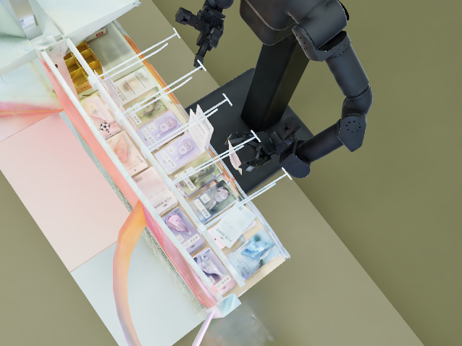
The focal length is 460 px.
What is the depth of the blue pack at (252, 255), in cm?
161.5
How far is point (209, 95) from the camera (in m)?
2.530
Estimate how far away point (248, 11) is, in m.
1.488
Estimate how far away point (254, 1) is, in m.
1.362
